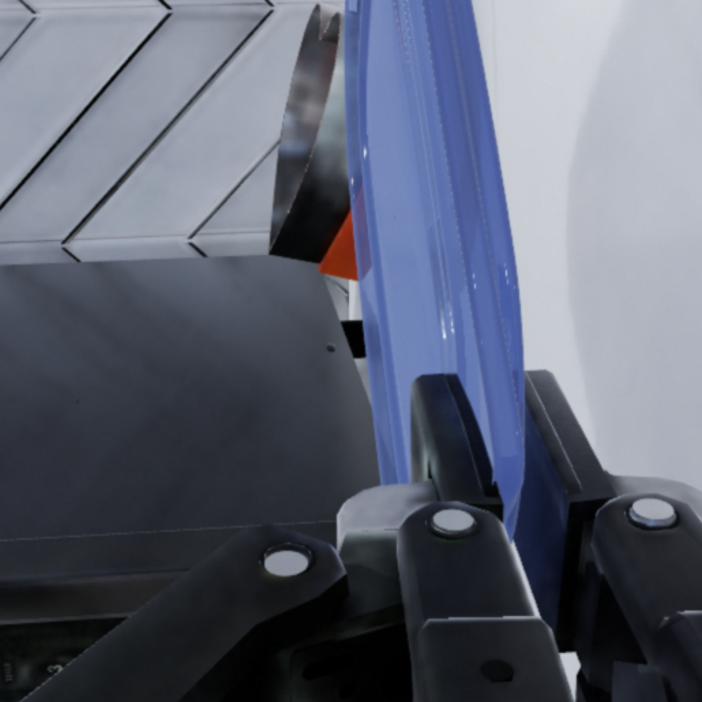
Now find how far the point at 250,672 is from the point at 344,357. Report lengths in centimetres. Approximately 48.2 centimeters.
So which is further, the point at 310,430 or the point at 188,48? It would be the point at 188,48.
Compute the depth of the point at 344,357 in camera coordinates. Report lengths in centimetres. 60.3 centimeters or so.
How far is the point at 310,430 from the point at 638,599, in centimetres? Approximately 41.1 centimeters.
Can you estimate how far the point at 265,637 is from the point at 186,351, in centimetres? The distance is about 50.5 centimeters.
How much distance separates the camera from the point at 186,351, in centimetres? 61.2 centimeters, roughly.
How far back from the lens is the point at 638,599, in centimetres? It's 11.7 centimeters away.
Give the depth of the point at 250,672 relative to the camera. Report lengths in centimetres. The camera is 12.2 centimeters from the point at 250,672.
